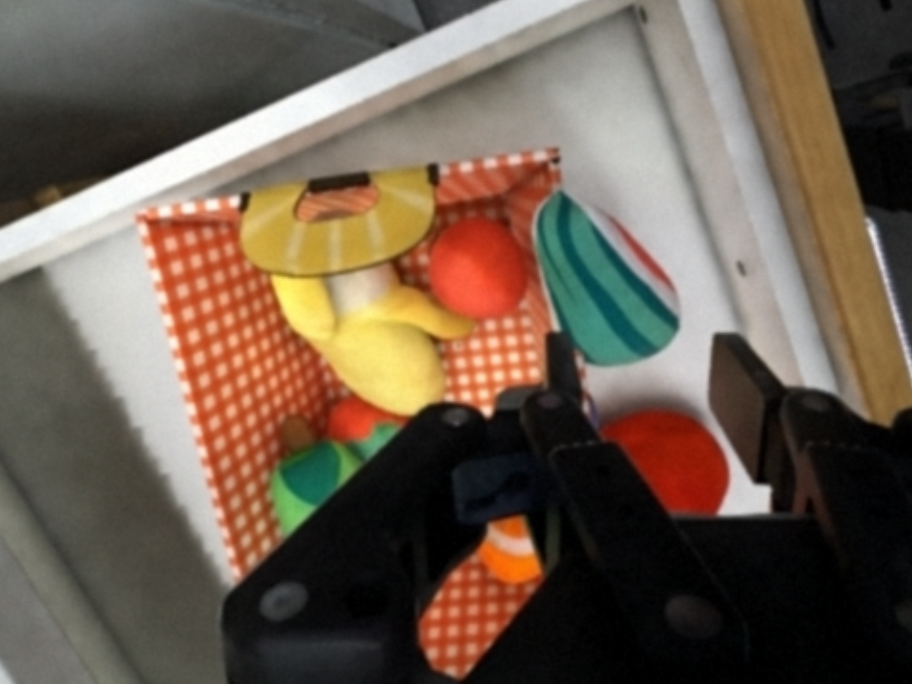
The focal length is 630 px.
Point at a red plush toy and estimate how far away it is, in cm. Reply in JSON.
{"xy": [480, 246], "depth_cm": 30.8}
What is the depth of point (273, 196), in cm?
25.9
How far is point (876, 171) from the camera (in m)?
0.580
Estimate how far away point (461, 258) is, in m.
0.304
